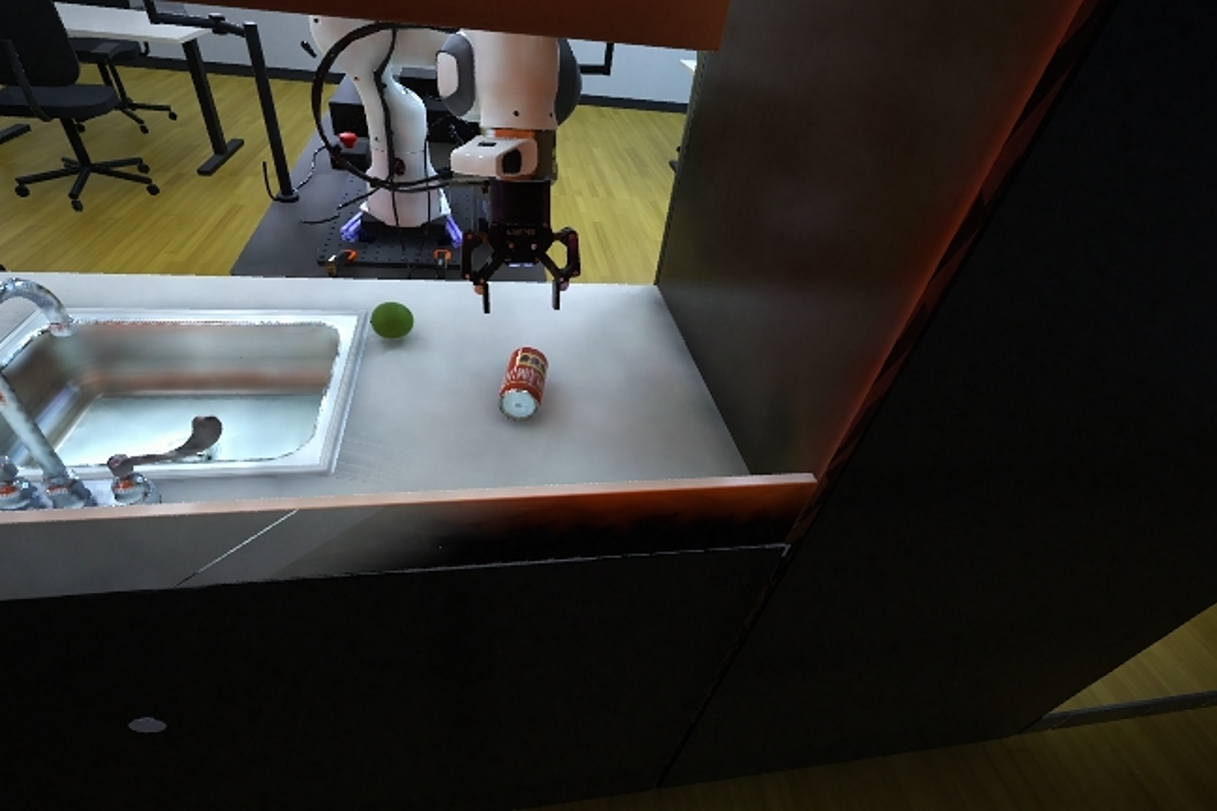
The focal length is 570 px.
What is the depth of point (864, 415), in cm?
54.5
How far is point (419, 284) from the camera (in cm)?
102.6
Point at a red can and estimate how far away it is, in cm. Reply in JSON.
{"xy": [521, 389], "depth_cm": 74.0}
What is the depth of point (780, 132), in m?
0.654
